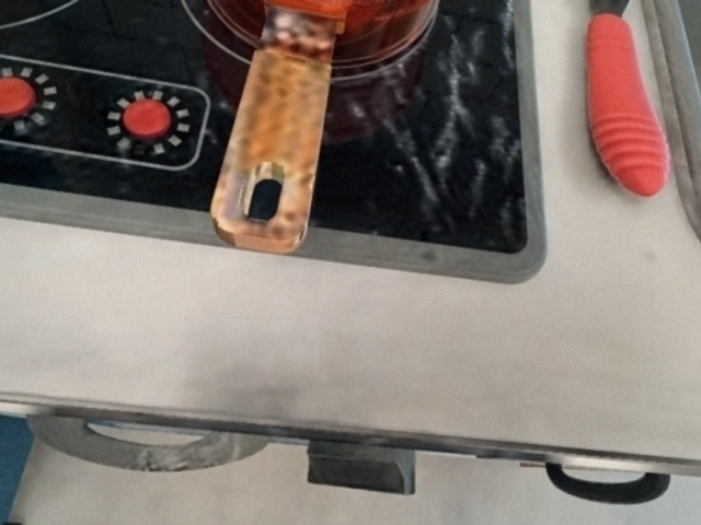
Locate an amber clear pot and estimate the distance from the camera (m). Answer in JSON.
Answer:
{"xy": [277, 95], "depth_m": 0.117}

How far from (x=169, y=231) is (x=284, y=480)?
690mm

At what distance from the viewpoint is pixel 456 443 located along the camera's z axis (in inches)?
3.48

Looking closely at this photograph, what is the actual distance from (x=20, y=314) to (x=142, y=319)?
29 millimetres

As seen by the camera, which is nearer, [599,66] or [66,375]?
[66,375]

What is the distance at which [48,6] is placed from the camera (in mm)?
151

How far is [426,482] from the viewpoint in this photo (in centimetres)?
75.3

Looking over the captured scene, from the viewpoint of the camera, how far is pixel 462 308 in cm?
13.6

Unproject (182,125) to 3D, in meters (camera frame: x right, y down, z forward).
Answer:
(-0.049, -0.040, 0.141)

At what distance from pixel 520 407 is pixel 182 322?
9.1 centimetres

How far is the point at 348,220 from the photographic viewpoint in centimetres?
13.7

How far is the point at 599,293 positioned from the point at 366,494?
27.11 inches

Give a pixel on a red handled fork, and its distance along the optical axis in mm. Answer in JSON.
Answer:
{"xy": [632, 149], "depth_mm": 144}

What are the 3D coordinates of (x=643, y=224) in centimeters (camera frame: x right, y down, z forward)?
(9.5, -1.2, 15.4)

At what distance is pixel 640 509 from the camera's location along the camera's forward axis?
0.78 metres

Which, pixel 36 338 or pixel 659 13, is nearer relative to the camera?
pixel 36 338

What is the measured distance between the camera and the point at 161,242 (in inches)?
5.19

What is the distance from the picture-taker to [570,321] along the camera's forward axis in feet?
0.45

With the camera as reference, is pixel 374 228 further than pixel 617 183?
No
